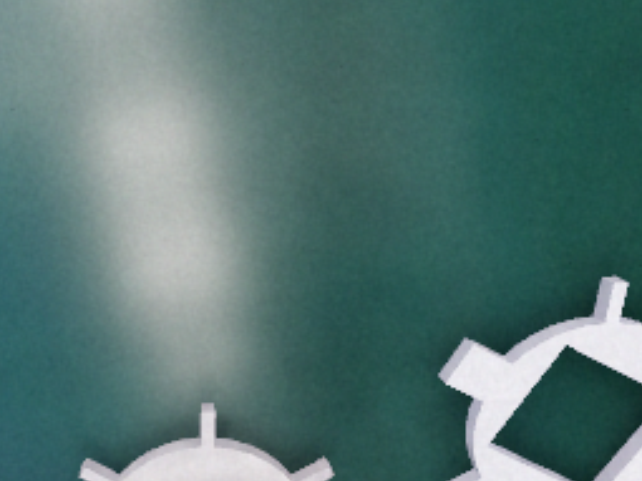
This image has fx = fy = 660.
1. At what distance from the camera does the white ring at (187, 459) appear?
106 millimeters
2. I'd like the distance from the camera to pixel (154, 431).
108 millimeters
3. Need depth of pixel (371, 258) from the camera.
108 millimeters
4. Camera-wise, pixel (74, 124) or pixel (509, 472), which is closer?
pixel (74, 124)
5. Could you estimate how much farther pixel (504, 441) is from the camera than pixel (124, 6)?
33 millimeters
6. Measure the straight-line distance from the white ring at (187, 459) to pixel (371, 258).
45 millimeters
